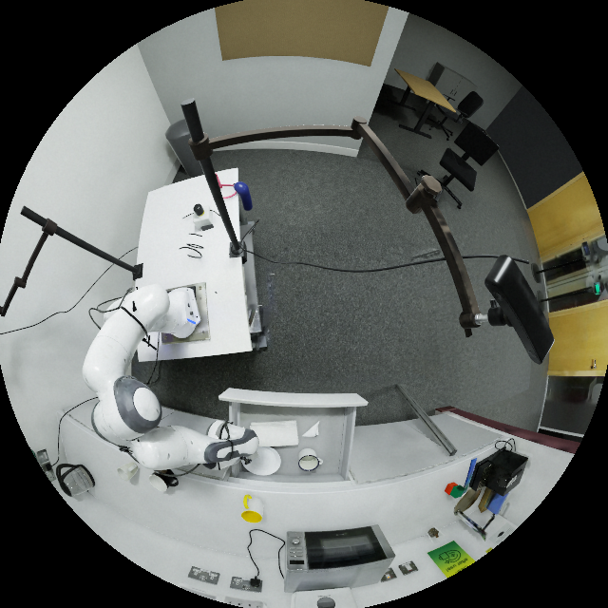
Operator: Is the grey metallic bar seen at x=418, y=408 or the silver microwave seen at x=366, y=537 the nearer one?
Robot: The silver microwave.
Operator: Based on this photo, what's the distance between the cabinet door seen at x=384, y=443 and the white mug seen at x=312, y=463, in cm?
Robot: 55.9 cm.
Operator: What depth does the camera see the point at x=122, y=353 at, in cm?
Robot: 33.8 cm.
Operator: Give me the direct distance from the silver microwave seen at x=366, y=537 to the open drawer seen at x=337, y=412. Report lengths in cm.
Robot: 66.6 cm.
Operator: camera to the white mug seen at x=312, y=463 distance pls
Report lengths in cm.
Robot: 79.9 cm.
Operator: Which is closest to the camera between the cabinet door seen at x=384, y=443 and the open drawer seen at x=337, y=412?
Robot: The open drawer.
